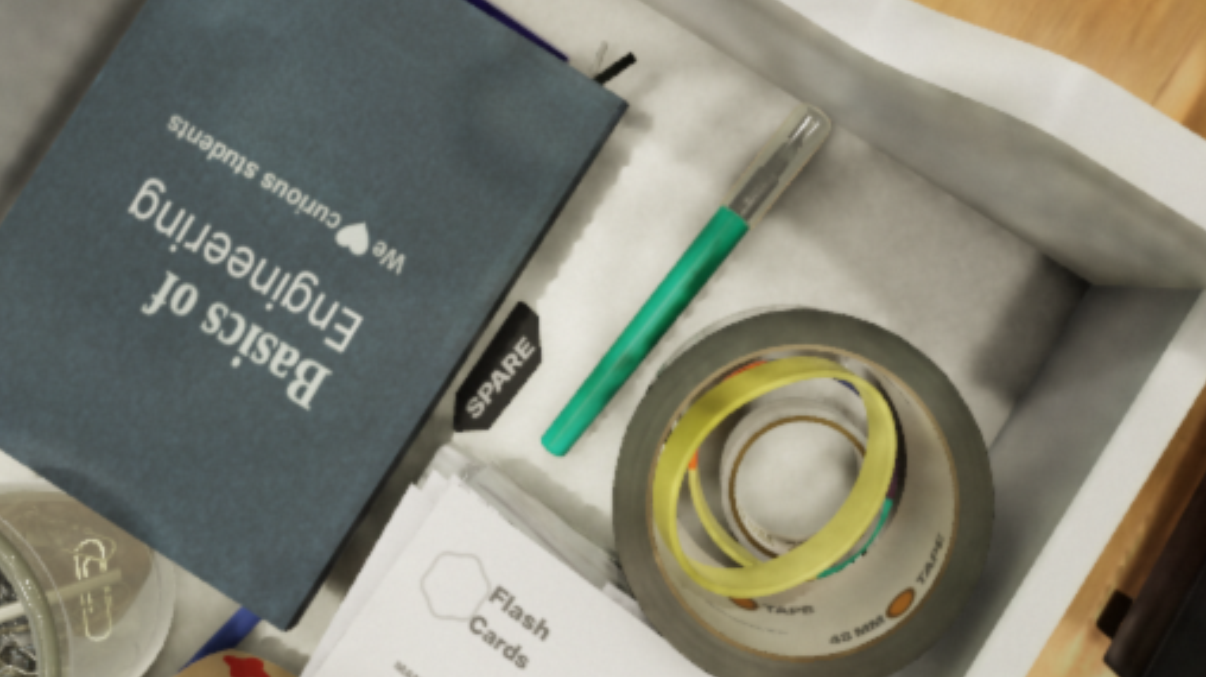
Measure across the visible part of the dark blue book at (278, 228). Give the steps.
Actual size ≈ 13.3 cm
Opposite edges: (81, 102), (472, 353)
Size in pixels = sqrt((472 - 81)^2 + (353 - 102)^2) = 465 px
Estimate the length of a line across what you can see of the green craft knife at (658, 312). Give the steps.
Actual size ≈ 9.1 cm
Opposite edges: (548, 451), (736, 216)
Size in pixels = sqrt((736 - 548)^2 + (451 - 216)^2) = 301 px
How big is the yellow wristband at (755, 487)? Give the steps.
Actual size ≈ 6.9 cm
Opposite edges: (667, 547), (885, 401)
Size in pixels = sqrt((885 - 667)^2 + (547 - 401)^2) = 262 px
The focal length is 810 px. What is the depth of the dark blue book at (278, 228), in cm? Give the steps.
Depth = focal length * actual size / size in pixels = 810 * 13.3 / 465 = 23.2 cm
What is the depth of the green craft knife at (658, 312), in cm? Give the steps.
Depth = focal length * actual size / size in pixels = 810 * 9.1 / 301 = 24.5 cm
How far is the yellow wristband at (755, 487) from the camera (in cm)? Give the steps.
Depth = focal length * actual size / size in pixels = 810 * 6.9 / 262 = 21.3 cm
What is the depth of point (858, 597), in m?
0.232
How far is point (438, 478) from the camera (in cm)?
22.3
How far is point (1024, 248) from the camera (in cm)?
25.8
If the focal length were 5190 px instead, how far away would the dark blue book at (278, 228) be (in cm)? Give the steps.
Depth = focal length * actual size / size in pixels = 5190 * 13.3 / 465 = 148.4 cm
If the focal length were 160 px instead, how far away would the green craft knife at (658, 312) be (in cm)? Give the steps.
Depth = focal length * actual size / size in pixels = 160 * 9.1 / 301 = 4.8 cm
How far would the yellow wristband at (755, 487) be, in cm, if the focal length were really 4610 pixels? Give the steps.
Depth = focal length * actual size / size in pixels = 4610 * 6.9 / 262 = 121.4 cm
